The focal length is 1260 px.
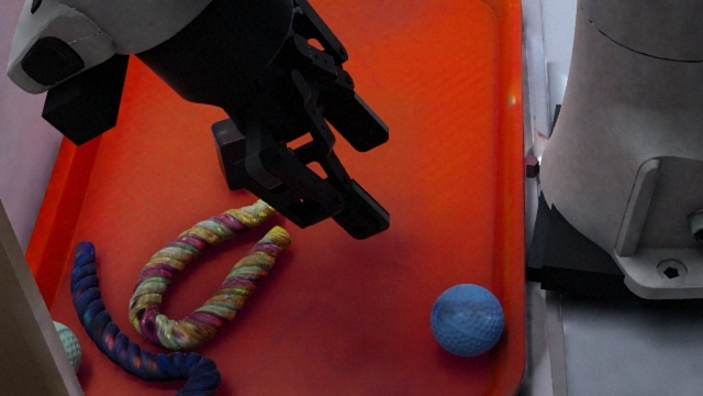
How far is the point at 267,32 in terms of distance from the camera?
1.946 ft

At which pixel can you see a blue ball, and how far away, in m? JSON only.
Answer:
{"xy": [460, 310], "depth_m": 0.686}

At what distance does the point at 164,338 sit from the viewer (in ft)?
2.36

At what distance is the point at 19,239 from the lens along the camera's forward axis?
775mm

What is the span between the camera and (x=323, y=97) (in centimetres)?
69.7

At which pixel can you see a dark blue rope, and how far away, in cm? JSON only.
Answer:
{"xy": [176, 370], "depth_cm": 70.4}

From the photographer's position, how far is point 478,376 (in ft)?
2.31

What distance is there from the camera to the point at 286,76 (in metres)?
0.62

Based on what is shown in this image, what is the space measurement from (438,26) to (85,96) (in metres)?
0.37

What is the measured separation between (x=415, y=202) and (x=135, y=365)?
204 millimetres

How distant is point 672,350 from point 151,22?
353 mm

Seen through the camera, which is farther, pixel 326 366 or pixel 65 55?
pixel 326 366

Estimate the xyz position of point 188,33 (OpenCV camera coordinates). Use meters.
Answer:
(-0.074, -0.075, 0.575)

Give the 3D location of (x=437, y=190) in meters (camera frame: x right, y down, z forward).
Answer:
(0.055, -0.005, 0.800)

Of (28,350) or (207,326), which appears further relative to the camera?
(207,326)

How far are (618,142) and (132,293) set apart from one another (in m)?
0.30

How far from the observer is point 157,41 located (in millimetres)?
569

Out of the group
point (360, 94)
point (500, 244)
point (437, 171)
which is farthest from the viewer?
point (360, 94)

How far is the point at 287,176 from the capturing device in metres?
0.60
